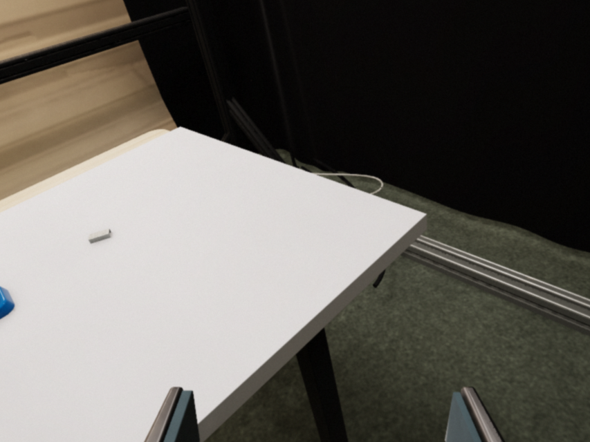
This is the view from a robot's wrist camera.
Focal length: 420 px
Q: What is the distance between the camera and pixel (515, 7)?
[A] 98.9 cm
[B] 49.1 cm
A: [A]
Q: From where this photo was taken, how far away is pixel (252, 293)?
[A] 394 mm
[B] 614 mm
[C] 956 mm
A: [A]
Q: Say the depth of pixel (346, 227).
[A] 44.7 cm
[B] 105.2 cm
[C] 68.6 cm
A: [A]
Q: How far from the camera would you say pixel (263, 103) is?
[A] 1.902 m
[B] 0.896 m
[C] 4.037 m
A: [A]
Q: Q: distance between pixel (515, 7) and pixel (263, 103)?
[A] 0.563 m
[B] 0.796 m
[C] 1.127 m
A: [C]
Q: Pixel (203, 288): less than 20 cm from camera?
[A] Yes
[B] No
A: [B]
